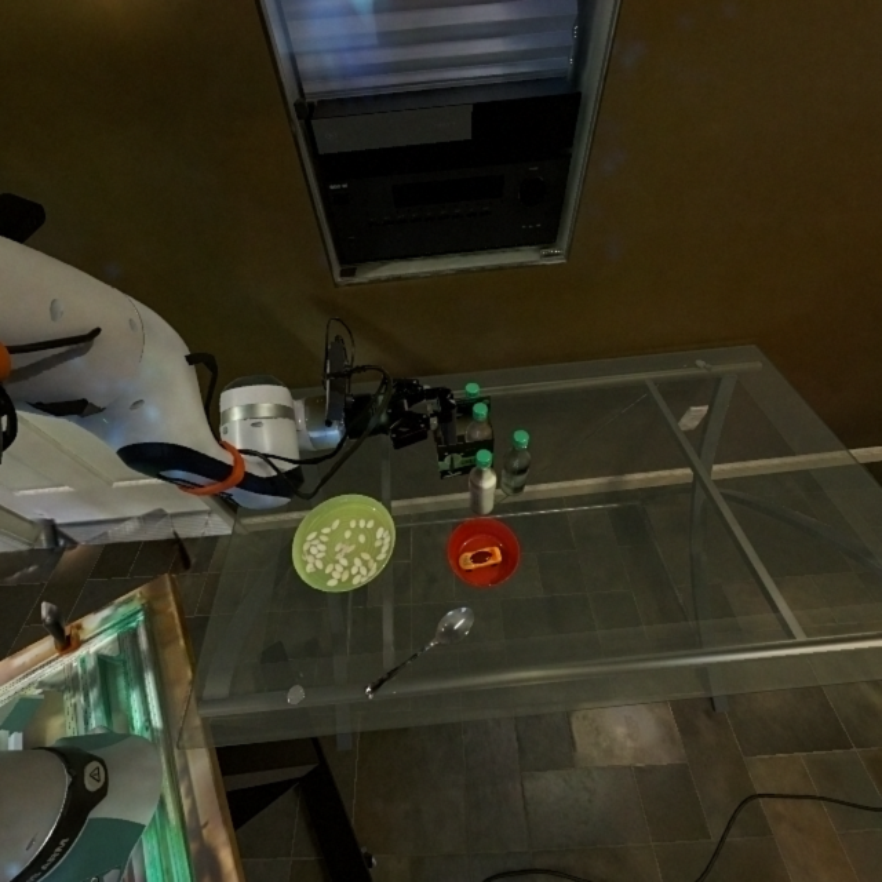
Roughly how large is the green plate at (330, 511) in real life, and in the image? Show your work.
Actual span ≈ 18.5 cm
Edge pixels: (305, 581), (381, 505)
Span in the image = √((381 − 305)² + (581 − 505)²) = 107 px
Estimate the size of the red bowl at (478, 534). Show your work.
Actual span ≈ 12.0 cm
Edge pixels: (448, 552), (519, 552)
Span in the image = 519 − 448 = 71 px
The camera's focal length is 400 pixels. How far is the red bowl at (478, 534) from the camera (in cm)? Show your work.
Distance = focal length × actual span / span in the image = 400 × 12.0 / 71 = 67.6 cm
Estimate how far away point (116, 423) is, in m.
0.320
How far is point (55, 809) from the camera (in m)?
0.406
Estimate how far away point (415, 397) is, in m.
0.674
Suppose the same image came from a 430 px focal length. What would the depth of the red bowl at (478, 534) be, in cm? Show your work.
Distance = focal length × actual span / span in the image = 430 × 12.0 / 71 = 72.7 cm
